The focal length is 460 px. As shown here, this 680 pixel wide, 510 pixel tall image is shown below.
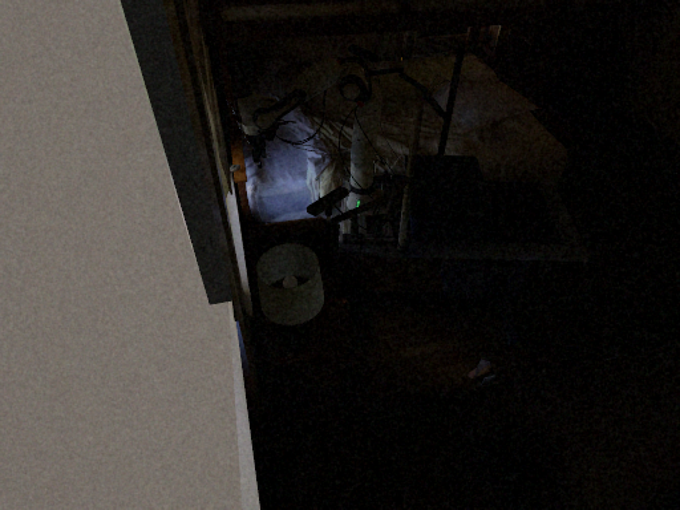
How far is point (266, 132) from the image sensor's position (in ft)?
6.759

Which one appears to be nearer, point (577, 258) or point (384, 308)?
point (577, 258)

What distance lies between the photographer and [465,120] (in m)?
2.977

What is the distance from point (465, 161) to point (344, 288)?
1.016 meters

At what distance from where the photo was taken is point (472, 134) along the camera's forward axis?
9.807 feet

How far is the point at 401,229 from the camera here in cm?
209.5

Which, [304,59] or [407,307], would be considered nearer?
[407,307]

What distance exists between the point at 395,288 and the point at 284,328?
109.8 centimetres

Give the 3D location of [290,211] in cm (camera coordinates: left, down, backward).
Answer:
(29.6, -25.6, -270.9)

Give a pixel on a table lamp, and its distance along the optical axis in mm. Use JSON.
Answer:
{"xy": [290, 311], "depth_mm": 1843}

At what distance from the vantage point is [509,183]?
2.574 m

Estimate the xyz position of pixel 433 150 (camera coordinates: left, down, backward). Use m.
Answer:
(-0.590, -0.657, -2.872)

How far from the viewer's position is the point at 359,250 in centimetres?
218.9

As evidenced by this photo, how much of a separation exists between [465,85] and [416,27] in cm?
65.8

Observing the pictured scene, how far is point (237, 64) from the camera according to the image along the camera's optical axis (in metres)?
3.281

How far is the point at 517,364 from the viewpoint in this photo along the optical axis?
2696 millimetres

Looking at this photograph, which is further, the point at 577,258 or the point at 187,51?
the point at 577,258

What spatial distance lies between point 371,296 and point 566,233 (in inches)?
46.16
